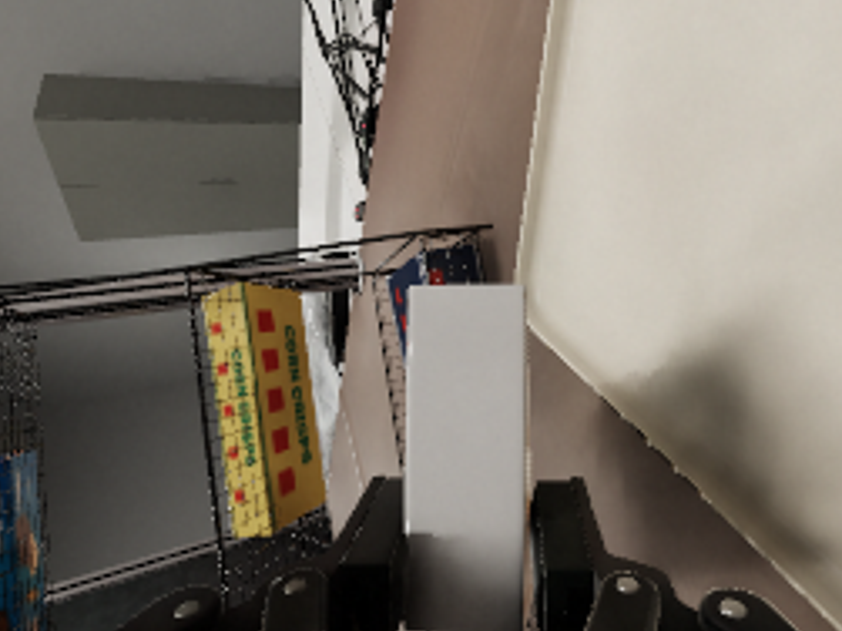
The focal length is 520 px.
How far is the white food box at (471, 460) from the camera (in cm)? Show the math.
True size ~ 3.4 cm
Edge pixels: (406, 460), (529, 461)
Size in the image = sqrt((529 - 406)**2 + (461 - 460)**2) = 123 px
Distance = focal length * true size / size in the image = 520 * 3.4 / 123 = 14.4 cm
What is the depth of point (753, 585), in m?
0.244
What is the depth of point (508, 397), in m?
0.148
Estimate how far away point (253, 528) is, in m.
0.403
